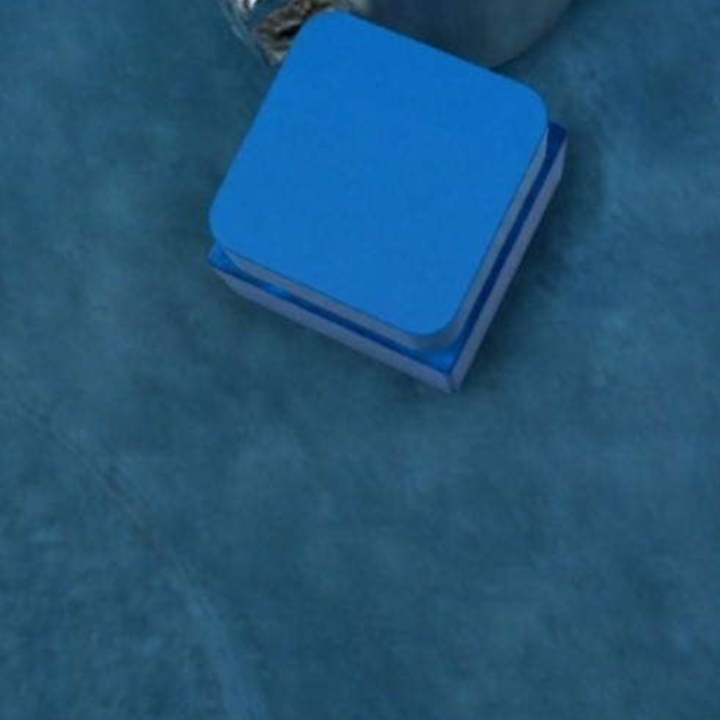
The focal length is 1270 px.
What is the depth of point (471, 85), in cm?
27.0
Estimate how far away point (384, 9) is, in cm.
29.8
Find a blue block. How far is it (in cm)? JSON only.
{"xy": [373, 128], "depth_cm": 27.2}
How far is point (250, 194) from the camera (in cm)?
27.5
